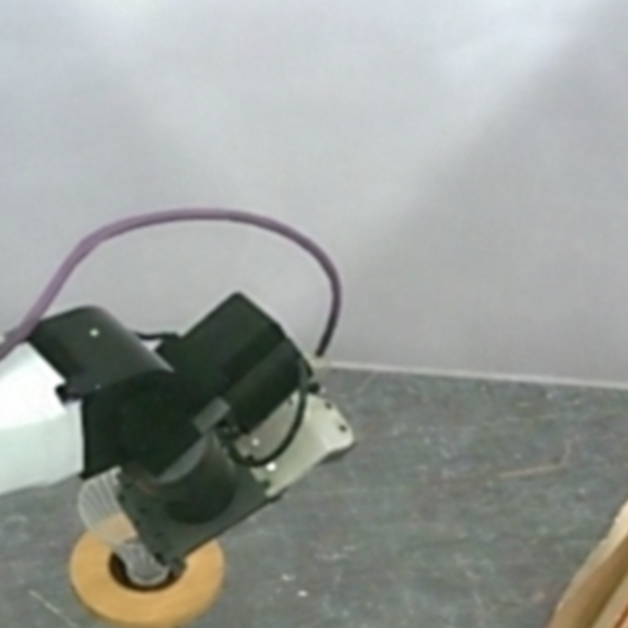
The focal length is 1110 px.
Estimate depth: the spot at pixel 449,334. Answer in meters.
Approx. 1.31 meters

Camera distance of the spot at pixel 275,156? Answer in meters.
Approx. 1.19 meters

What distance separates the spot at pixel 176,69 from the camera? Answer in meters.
Approx. 1.14 meters

